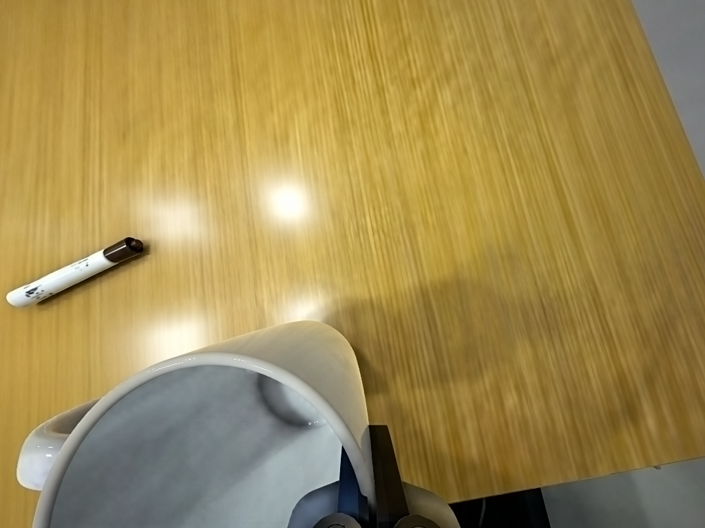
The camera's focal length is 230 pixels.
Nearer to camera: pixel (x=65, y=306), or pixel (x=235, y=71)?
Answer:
pixel (x=65, y=306)
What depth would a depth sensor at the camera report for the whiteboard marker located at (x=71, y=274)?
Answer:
8.2 inches
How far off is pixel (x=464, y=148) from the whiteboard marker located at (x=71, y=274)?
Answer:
16.0 inches
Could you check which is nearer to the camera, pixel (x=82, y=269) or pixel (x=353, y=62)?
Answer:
pixel (x=82, y=269)
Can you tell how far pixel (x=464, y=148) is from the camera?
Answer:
9.5 inches
